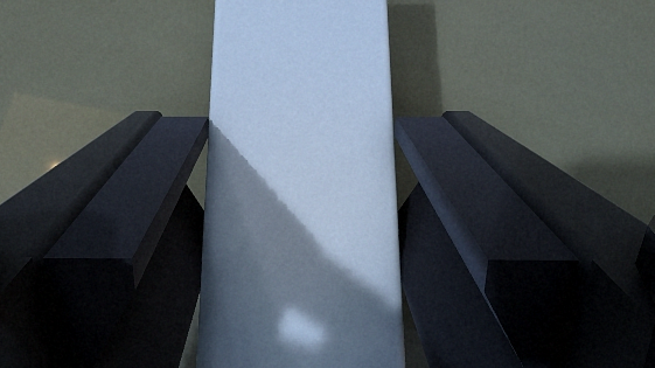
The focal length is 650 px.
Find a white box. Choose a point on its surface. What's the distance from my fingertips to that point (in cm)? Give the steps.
Where the fingertips would meet: pixel (301, 182), depth ≈ 10.7 cm
White box: pixel (285, 102), depth ≈ 10.5 cm
Forward = object depth - fingertip depth = 10.5 - 10.7 = -0.2 cm
Right of the fingertips ≈ -0.3 cm
Down from the fingertips ≈ -1.3 cm
Total distance = √(forward² + right² + down²) = √((-0.2)² + (-0.3)² + (-1.3)²) = 1.3 cm
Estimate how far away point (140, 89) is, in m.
0.157
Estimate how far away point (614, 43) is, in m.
0.158
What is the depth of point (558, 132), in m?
0.151
